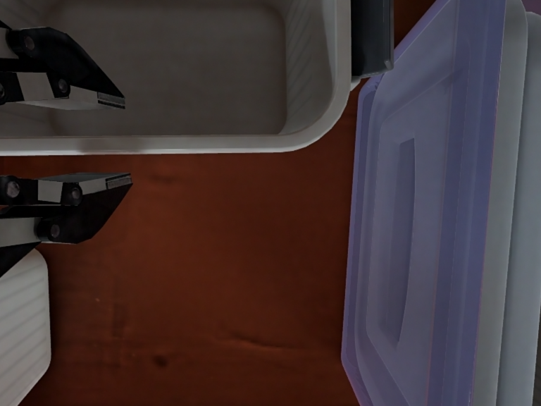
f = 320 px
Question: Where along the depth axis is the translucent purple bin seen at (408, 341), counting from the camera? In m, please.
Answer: 0.17

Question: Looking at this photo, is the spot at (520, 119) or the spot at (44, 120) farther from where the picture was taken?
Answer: spot at (44, 120)

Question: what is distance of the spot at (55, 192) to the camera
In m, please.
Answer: 0.11

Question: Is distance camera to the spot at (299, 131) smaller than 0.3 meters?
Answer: Yes

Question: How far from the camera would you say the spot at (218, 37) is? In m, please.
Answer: 0.28

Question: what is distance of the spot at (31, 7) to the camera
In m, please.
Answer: 0.25

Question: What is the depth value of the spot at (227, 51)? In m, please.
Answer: 0.28

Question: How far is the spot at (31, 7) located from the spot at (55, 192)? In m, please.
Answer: 0.24

